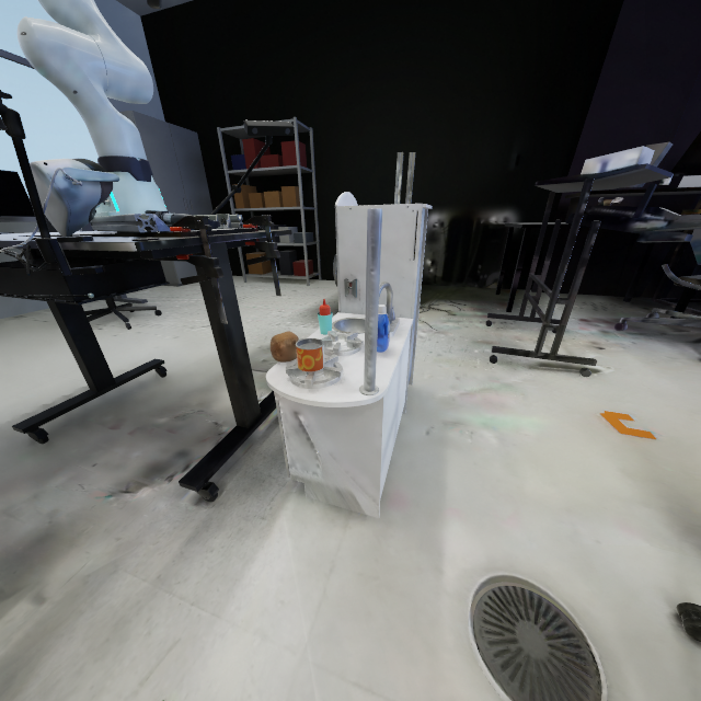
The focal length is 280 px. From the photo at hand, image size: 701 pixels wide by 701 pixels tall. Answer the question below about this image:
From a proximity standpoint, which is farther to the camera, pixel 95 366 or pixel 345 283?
pixel 95 366

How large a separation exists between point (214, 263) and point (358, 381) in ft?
1.440

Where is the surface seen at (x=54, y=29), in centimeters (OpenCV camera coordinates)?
(-64.0, -69.5, 60.0)

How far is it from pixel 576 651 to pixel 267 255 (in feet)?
3.946

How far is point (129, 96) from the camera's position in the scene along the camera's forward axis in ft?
2.431

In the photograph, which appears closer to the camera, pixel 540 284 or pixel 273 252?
pixel 273 252

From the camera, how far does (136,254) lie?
876 mm

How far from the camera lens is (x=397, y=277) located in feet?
3.262

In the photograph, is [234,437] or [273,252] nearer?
[273,252]

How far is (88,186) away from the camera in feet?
1.997

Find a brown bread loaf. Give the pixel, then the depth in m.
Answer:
[287, 340], 0.717 m

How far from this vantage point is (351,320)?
3.435 feet

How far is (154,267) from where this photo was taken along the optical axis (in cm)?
100.5

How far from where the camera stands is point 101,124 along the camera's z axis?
0.696m

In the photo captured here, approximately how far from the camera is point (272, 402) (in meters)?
1.181

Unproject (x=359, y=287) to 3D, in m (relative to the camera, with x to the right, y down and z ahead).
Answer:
(0.035, -0.239, 1.053)

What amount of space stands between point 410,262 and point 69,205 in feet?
2.914

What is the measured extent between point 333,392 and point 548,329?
1417mm
